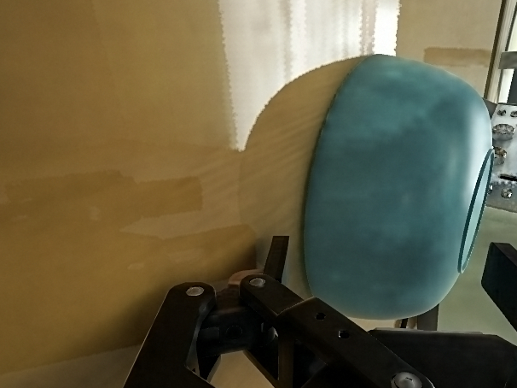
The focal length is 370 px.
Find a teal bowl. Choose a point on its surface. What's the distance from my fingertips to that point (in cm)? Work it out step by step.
Where the fingertips would meet: at (381, 247), depth ≈ 17.3 cm
Teal bowl: at (408, 135), depth ≈ 17.0 cm
Ahead = object depth − fingertip depth = 17.0 − 17.3 = -0.3 cm
Right of the fingertips ≈ 1.2 cm
Down from the fingertips ≈ -5.1 cm
Straight-line distance = √(ahead² + right² + down²) = √((-0.3)² + 1.2² + (-5.1)²) = 5.2 cm
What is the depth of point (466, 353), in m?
0.091
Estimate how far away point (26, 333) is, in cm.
8.7
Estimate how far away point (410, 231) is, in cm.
17.2
